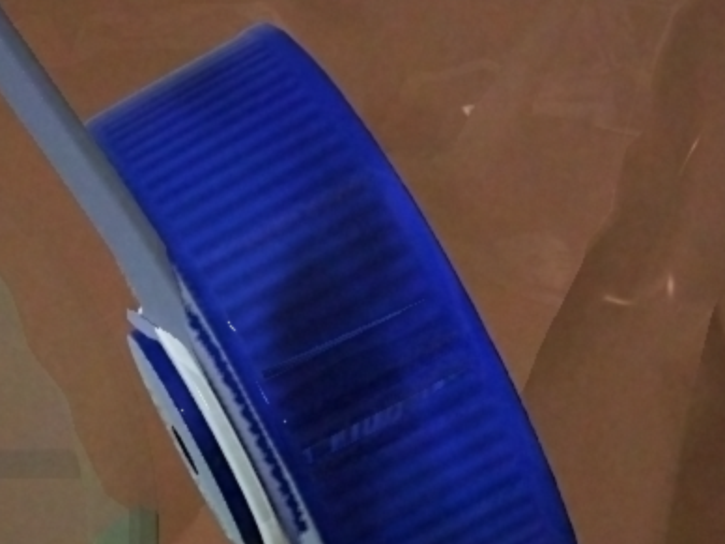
**Question:** The blue water bottle @ [292, 210]: more than 60 cm from the lens or not?
**Answer:** Nope

**Question:** The spot at pixel [277, 66]: more than 61 cm from the lens or not?
**Answer:** Nope

**Question:** The spot at pixel [426, 498]: more than 50 cm from the lens or not?
**Answer:** Nope

**Question:** The spot at pixel [284, 40]: more than 10 cm from the lens or not?
**Answer:** Yep

**Question:** The spot at pixel [172, 393]: more than 60 cm from the lens or not?
**Answer:** Nope

**Question:** The spot at pixel [228, 240]: more than 20 cm from the lens or not?
**Answer:** Yep

**Question:** Does the gap between the lens and the spot at pixel [251, 66] exceed 20 cm?
**Answer:** Yep

